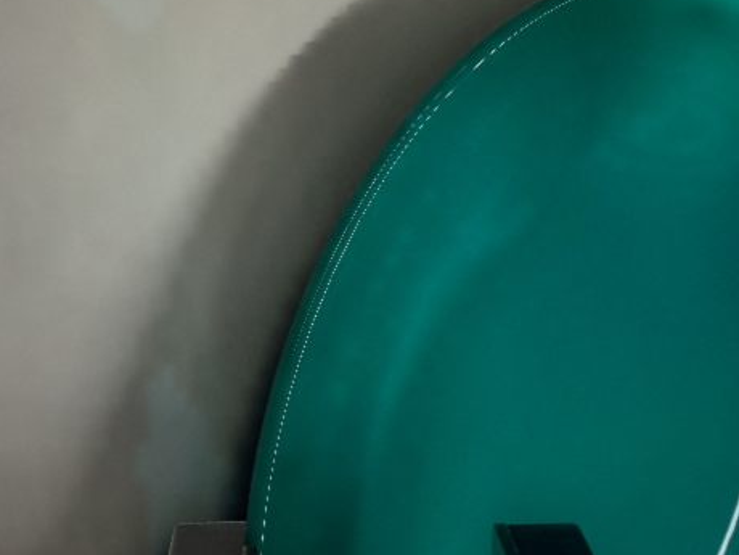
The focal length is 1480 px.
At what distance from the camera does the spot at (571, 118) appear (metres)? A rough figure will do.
0.14 m.

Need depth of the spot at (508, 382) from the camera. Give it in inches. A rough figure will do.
6 in.

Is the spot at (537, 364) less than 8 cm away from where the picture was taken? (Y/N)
N.

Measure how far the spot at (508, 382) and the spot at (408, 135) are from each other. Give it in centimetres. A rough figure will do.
3 cm.

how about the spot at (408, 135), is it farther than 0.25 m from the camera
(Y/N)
N.

